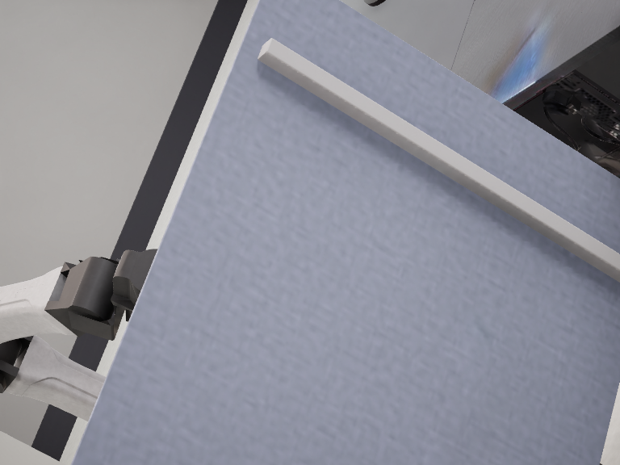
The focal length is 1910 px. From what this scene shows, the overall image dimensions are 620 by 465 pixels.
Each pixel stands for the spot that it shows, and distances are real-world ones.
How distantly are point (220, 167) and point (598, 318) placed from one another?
1.495ft

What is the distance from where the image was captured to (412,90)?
6.530ft

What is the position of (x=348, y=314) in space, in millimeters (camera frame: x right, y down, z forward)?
(37, 80, 1856)

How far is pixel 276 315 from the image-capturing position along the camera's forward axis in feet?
5.95

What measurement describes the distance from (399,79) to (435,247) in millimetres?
185

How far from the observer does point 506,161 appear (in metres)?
2.02

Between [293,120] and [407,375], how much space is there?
0.911 ft

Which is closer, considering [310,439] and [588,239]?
[310,439]

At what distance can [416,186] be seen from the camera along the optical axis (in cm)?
195.0

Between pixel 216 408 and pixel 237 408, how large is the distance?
0.02 meters

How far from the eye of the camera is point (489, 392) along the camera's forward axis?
1910 millimetres

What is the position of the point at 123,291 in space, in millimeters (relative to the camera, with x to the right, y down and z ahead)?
(-201, 63, 2060)

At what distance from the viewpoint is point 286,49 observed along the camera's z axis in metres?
1.90

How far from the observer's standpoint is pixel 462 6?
256.1 cm

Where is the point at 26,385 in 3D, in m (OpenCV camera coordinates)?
(-0.343, 0.185, 2.301)

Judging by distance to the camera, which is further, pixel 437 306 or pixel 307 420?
pixel 437 306

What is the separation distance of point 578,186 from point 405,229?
242mm

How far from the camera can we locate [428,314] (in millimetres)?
1904

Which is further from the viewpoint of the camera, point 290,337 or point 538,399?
point 538,399

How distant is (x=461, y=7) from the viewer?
2.56 meters

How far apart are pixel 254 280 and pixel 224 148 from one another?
13.4 cm
